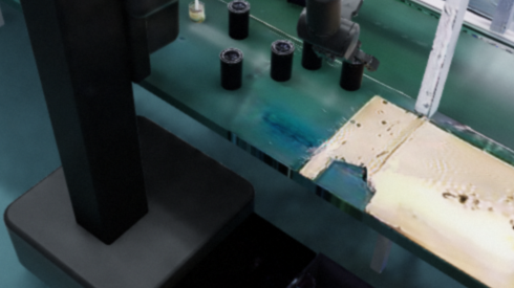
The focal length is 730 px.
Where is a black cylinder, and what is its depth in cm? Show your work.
Position in the image: (236, 59)
Edge pixels: (231, 48), (231, 91)
Size in the image = 91 - 48 = 43 px
Actual size ≈ 11.6 cm
Depth = focal length · actual size / size in the image = 730 · 11.6 / 43 = 196.9 cm
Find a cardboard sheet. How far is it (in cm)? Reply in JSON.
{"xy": [513, 225], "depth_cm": 169.5}
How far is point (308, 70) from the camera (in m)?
2.05
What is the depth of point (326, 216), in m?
2.67
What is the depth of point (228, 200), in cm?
230.3
